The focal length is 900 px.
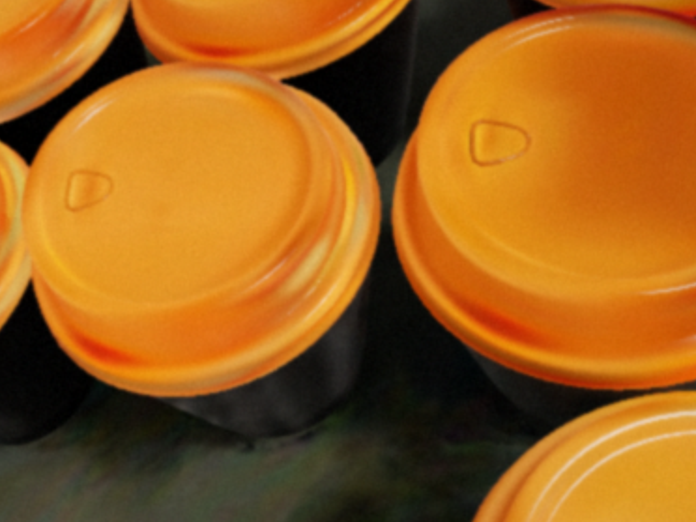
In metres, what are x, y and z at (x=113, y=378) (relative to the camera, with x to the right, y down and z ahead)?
(-0.054, 0.027, 0.203)

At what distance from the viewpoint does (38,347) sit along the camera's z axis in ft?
0.800

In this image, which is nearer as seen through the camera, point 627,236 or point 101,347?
point 627,236

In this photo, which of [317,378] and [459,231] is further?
[317,378]

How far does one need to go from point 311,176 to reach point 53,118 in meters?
0.108

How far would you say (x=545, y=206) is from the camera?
0.182 metres

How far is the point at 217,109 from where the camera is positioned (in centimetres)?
21.5

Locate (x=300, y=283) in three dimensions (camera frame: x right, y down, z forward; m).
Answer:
(-0.011, 0.005, 0.196)

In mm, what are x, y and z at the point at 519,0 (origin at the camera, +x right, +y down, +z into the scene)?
(45, -70, 252)

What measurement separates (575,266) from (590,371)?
0.070 feet

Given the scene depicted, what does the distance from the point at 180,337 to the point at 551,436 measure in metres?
0.077

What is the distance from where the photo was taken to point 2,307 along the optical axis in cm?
21.9

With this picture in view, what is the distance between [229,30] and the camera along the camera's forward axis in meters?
0.238

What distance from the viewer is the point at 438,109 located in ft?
0.639

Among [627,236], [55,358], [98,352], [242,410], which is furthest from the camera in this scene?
[55,358]

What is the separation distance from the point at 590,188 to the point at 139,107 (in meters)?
0.106

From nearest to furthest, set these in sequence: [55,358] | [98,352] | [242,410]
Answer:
[98,352]
[242,410]
[55,358]

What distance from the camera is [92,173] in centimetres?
20.8

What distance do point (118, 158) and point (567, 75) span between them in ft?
0.334

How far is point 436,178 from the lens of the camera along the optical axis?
18.6cm

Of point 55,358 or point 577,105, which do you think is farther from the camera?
point 55,358

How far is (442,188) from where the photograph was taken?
0.606ft

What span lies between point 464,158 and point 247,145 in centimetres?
5.1
